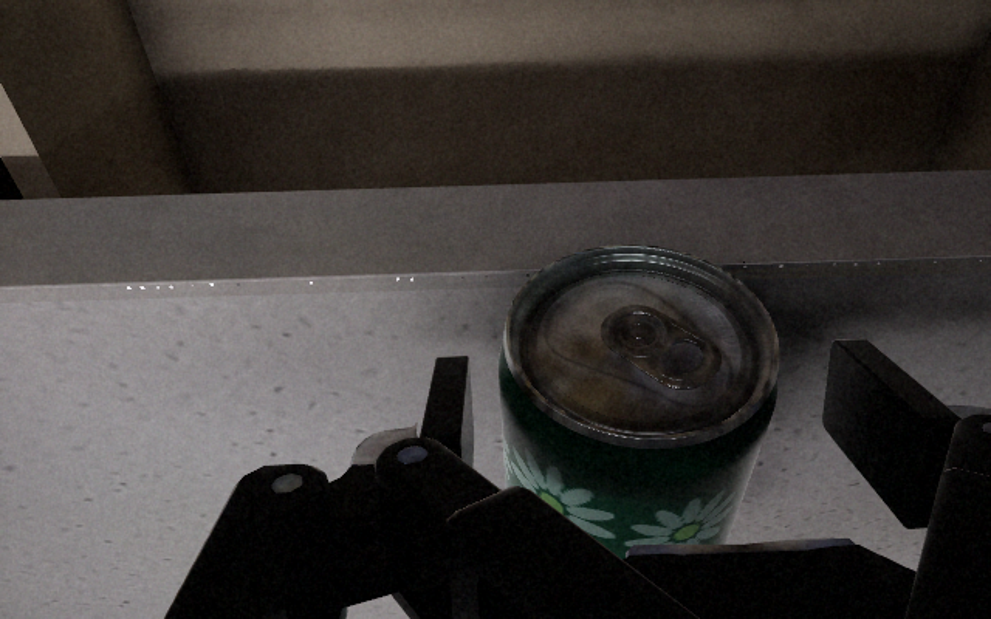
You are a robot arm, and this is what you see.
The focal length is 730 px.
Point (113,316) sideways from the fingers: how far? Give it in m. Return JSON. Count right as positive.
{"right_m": -0.13}
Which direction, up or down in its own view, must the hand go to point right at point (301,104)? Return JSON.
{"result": "up"}
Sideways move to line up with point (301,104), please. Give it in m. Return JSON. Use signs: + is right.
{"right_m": -0.12}
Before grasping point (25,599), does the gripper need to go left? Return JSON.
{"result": true}
